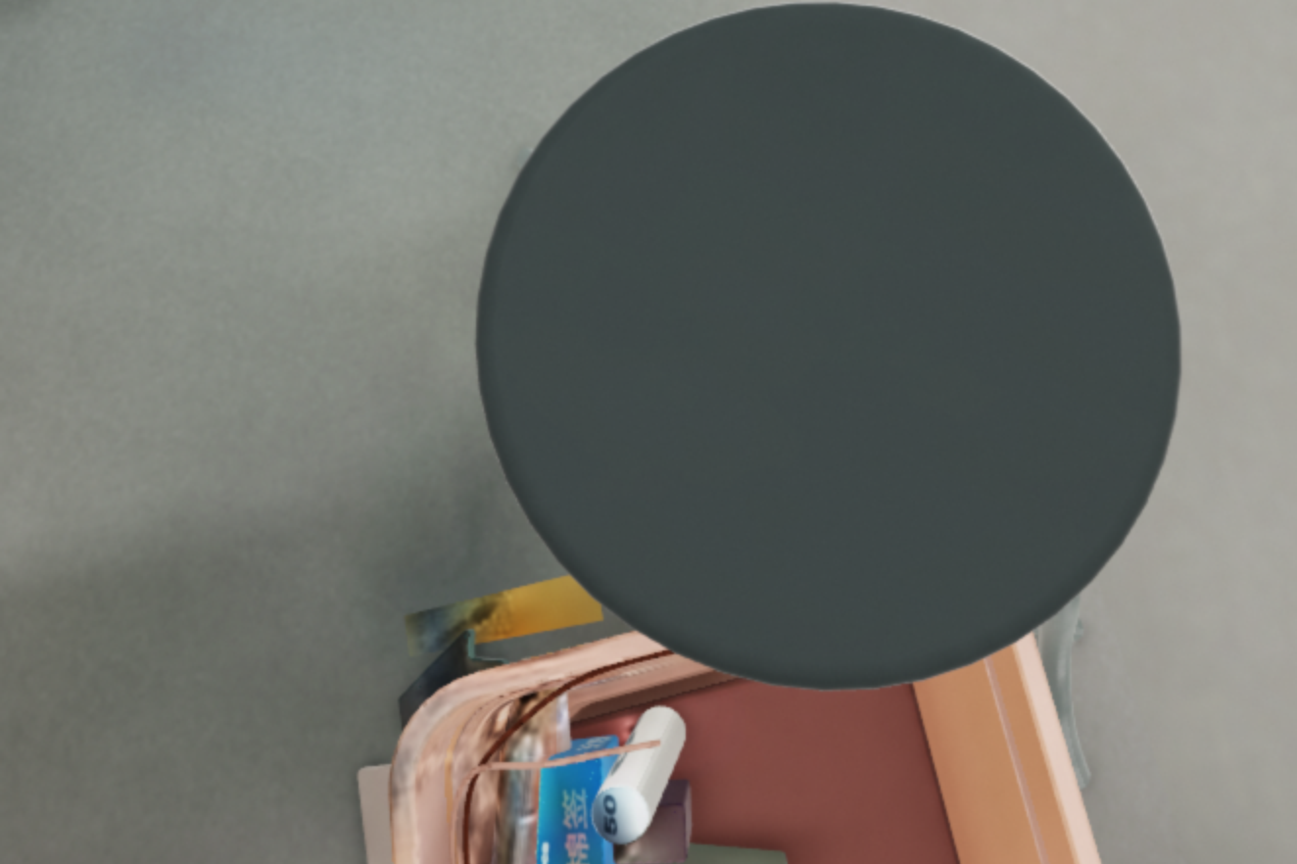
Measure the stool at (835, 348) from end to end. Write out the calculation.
True size: about 29.1 cm
Edges: (491, 237), (1165, 455)
Size in the image = sqrt((1165 - 491)^2 + (455 - 237)^2) = 708 px
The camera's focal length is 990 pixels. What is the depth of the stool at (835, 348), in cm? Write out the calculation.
Distance = focal length * true size / size in the image = 990 * 29.1 / 708 = 40.7 cm
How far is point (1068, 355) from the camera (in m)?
0.408
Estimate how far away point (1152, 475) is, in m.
0.398
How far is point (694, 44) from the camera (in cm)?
44.3
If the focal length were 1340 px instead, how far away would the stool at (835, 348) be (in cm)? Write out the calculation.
Distance = focal length * true size / size in the image = 1340 * 29.1 / 708 = 55.1 cm
